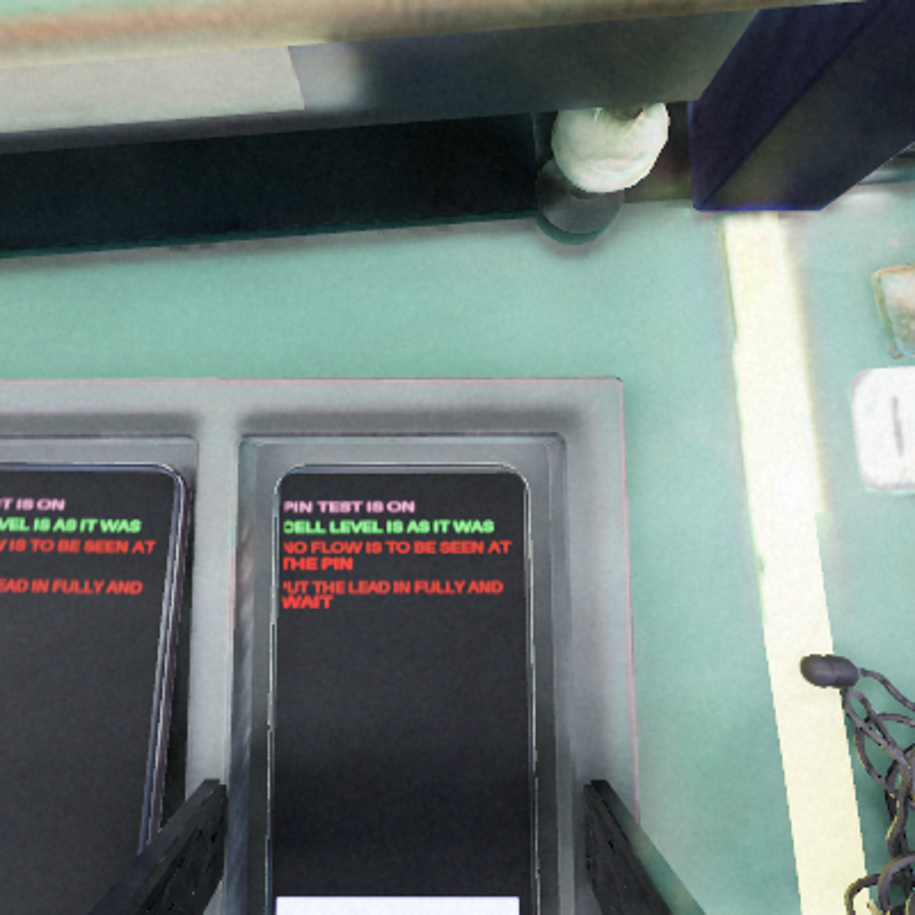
lateral correction for the tangled black cord at (836,666)	right 12 cm
end effector tip to the spot at (280,271) distance	16 cm
gripper-frame vertical shift to the tangled black cord at (836,666)	up 4 cm
Tool tip up/down in camera frame to the spot at (451,728)	up
lateral correction for the spot at (451,728)	right
